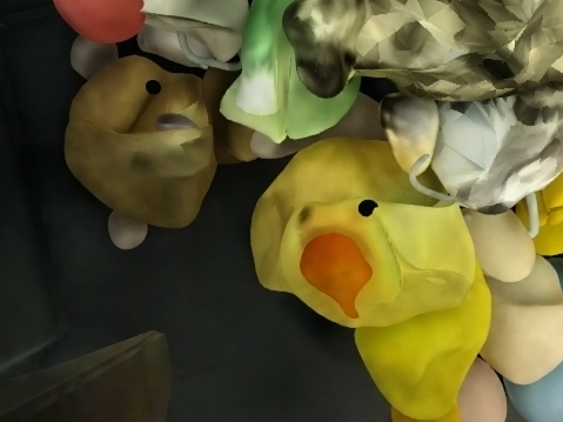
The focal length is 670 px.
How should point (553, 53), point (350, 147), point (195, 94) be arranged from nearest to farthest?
point (553, 53) < point (350, 147) < point (195, 94)

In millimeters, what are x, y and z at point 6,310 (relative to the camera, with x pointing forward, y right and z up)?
(166, -68, -25)

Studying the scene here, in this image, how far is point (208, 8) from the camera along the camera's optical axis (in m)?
0.158

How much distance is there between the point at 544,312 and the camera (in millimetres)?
159

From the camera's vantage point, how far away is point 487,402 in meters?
0.176

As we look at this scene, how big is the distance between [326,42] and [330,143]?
27 mm

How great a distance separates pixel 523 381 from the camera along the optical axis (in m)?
0.162

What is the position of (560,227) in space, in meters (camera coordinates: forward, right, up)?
(0.171, 0.071, -0.004)

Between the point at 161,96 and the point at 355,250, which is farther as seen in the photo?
the point at 161,96

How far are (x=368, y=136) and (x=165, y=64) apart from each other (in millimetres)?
73

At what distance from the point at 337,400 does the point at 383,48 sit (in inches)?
4.31

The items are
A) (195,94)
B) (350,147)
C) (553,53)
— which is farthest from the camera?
(195,94)

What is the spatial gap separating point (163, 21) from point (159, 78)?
2.3 centimetres

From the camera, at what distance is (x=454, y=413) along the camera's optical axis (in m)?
0.152

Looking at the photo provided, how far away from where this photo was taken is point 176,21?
154 millimetres

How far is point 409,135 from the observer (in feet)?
0.454

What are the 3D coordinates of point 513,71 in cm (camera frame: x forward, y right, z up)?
(12.2, 4.2, 2.5)

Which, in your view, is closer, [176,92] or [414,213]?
[414,213]

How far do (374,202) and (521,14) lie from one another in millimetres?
43

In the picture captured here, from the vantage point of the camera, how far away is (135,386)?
0.290ft

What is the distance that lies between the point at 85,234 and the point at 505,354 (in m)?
0.120

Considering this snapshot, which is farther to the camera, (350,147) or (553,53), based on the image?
(350,147)

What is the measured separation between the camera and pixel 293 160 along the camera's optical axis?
15.6 centimetres
